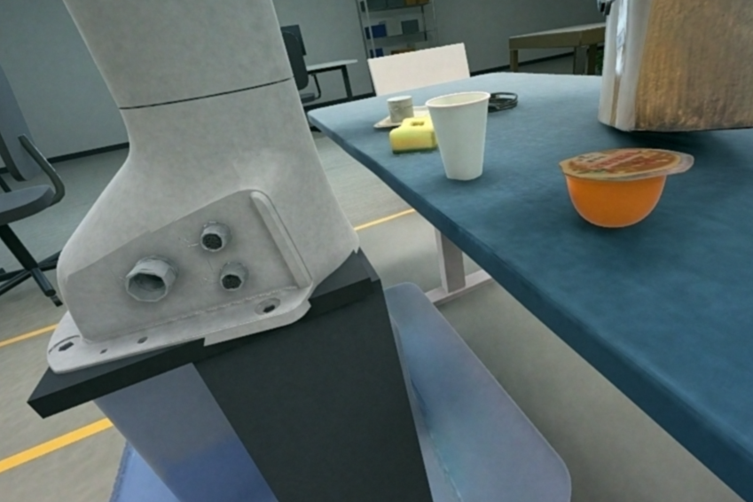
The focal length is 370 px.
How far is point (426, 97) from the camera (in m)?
1.06
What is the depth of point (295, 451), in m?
0.32
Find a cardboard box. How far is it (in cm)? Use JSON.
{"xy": [725, 6], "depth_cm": 33.4}
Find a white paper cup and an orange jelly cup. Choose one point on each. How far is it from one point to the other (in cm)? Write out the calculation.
White paper cup: pixel (455, 129), depth ≈ 40.5 cm
Orange jelly cup: pixel (600, 184), depth ≈ 27.0 cm
Offset across the image ≈ 12.4 cm
Depth offset = 40.5 − 27.0 = 13.5 cm
Total distance = √(offset across the image² + depth offset²) = √(12.4² + 13.5²) = 18.3 cm
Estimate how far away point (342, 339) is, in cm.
29.7
